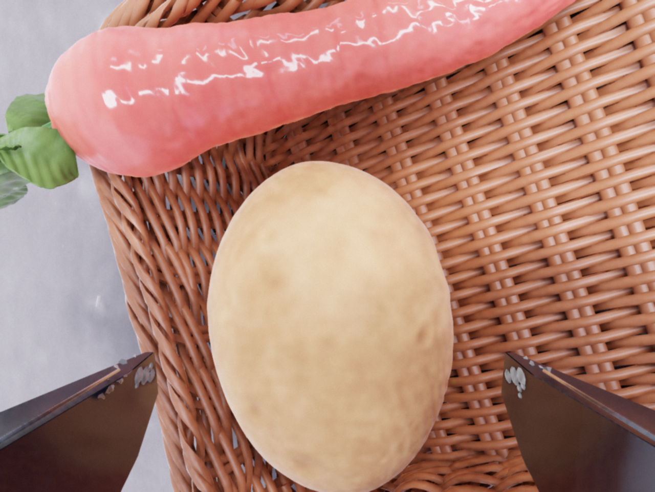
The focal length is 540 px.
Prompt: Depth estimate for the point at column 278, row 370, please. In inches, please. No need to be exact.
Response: 5

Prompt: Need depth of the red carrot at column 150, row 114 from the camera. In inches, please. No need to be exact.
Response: 5

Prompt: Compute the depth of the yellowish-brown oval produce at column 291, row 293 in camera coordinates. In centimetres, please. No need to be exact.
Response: 13

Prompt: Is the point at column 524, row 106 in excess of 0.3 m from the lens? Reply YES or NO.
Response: NO

